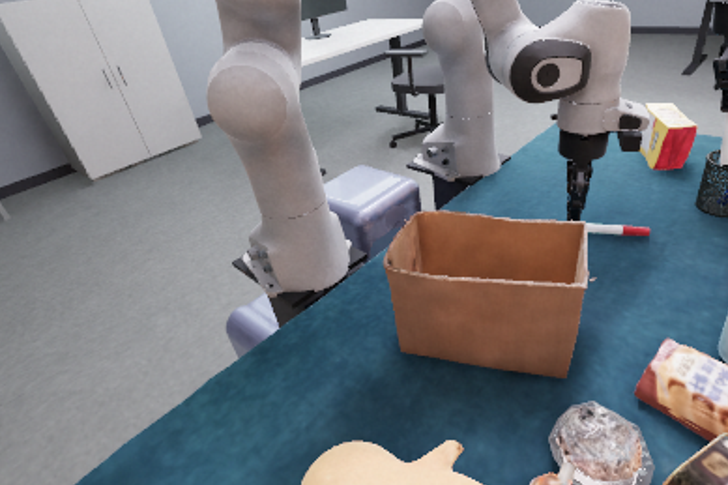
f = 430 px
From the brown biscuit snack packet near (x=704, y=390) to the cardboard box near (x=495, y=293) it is 243 millimeters.
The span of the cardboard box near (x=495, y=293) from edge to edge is 223 millimeters.
